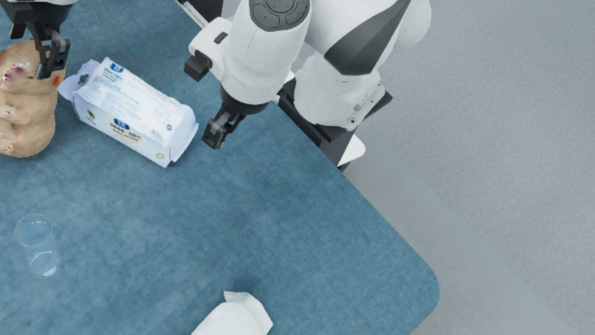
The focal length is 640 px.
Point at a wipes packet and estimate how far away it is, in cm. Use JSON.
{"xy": [105, 91], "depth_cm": 120.7}
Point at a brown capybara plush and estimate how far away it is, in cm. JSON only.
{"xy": [9, 111], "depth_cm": 108.6}
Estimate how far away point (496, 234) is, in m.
2.250
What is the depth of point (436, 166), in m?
2.350
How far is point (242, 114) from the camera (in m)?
0.918
